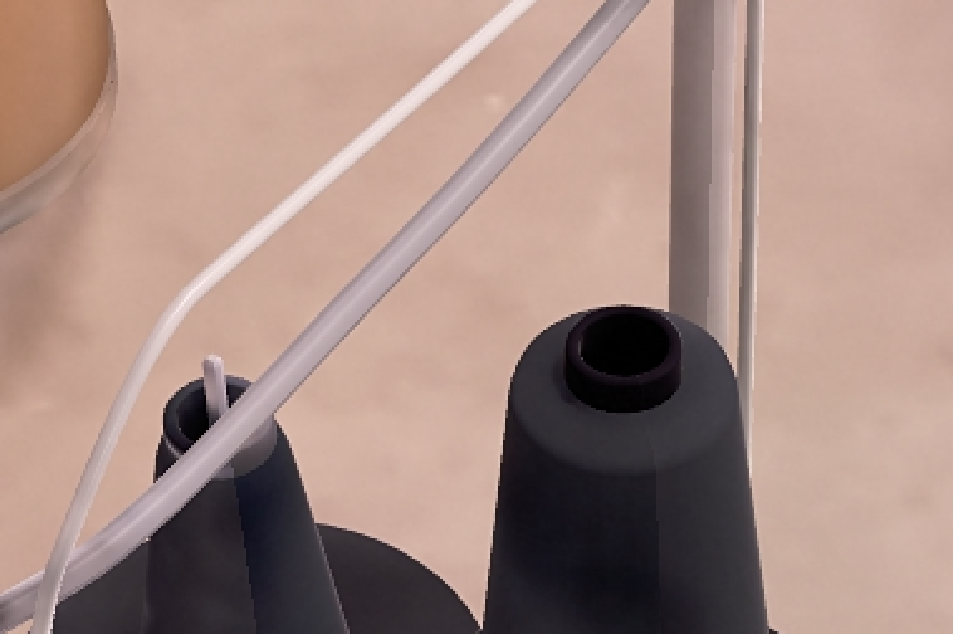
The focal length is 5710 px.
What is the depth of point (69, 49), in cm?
307.0
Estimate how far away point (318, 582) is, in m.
1.475
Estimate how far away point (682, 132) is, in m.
1.446
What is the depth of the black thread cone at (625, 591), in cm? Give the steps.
Physical size ~ 6.8 cm
Endpoints: (488, 577), (766, 607)
Size in pixels = sqrt((766 - 488)**2 + (607 - 577)**2) = 280 px
Depth = focal length * physical size / size in pixels = 5710 * 6.8 / 280 = 138.7 cm
